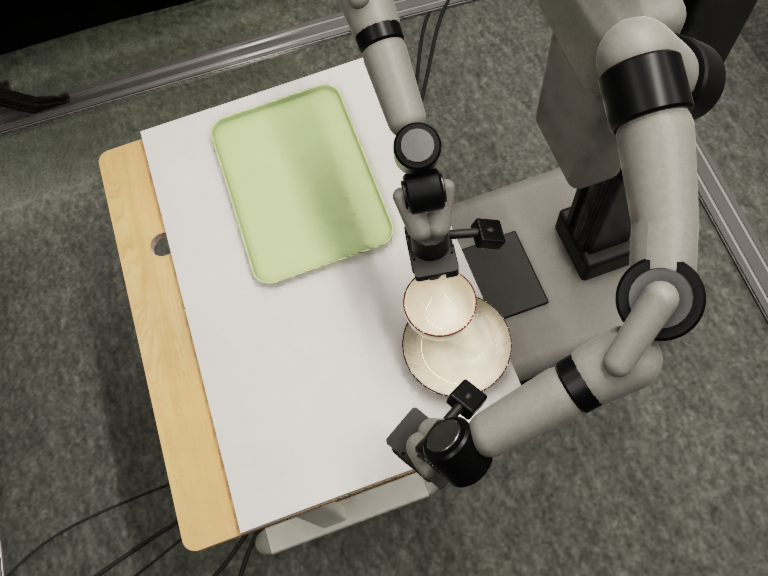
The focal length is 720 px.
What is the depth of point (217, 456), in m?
1.21
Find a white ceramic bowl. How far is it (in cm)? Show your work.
Position in the image: (445, 296)
Opposite edges: (404, 312), (476, 303)
Span in pixels = sqrt((476 - 404)^2 + (312 - 303)^2) = 73 px
Actual span ≈ 11.5 cm
Depth = focal length * actual span / span in pixels = 720 * 11.5 / 73 = 113.4 cm
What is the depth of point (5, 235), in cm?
209.0
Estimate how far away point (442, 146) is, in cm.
208.3
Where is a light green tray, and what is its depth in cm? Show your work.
Position in the image: (311, 172)
Opposite edges: (232, 205), (367, 160)
Span in pixels = sqrt((367 - 232)^2 + (205 - 160)^2) = 142 px
Actual span ≈ 26.9 cm
Depth = focal length * actual span / span in pixels = 720 * 26.9 / 142 = 136.4 cm
